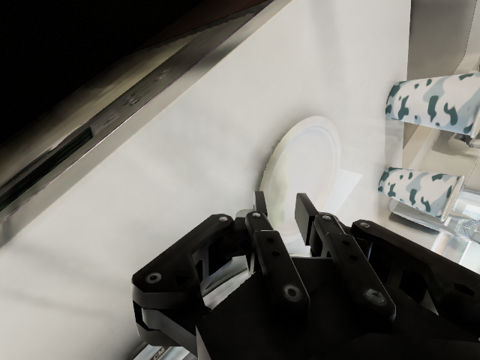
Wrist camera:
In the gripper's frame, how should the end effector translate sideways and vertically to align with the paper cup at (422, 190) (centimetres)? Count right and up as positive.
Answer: 30.2, -7.8
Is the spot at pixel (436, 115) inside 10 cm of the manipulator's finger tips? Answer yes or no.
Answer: No.
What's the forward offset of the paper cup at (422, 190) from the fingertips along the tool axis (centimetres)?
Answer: 21.8
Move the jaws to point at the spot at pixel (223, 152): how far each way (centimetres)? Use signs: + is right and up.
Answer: -4.2, 3.4
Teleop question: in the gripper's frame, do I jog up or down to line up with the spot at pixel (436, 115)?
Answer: up
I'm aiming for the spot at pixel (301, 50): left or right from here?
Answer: right
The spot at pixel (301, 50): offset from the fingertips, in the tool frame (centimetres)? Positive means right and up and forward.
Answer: 2.9, 11.8, 8.0
